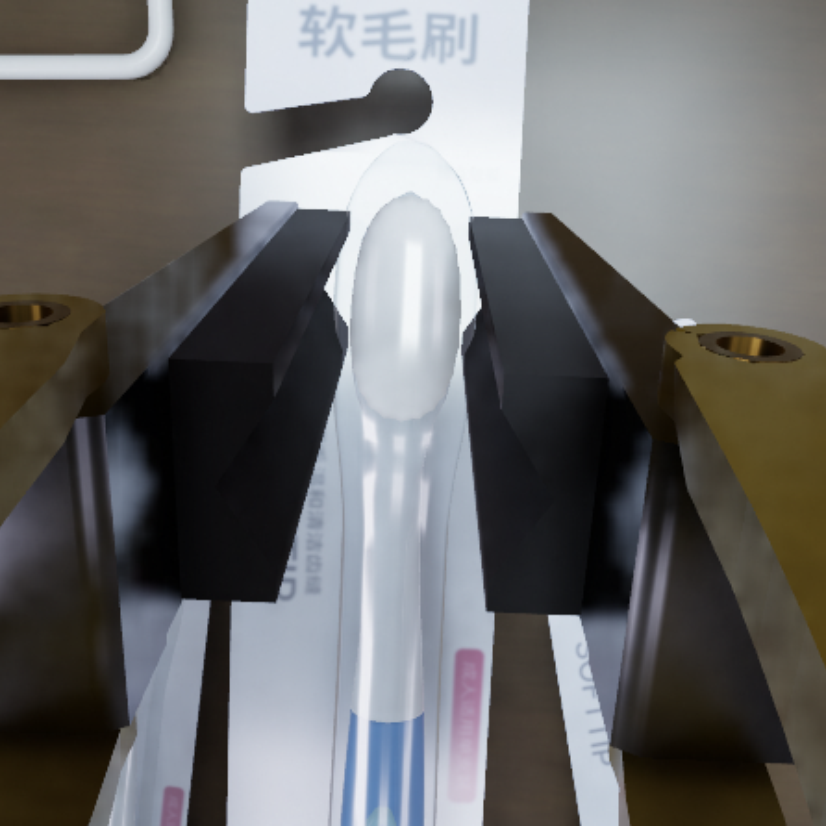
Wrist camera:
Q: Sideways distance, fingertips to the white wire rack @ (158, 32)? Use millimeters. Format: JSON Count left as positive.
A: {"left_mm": 51}
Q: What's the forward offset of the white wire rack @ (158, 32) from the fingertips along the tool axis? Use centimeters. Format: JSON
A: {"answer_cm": 6.8}
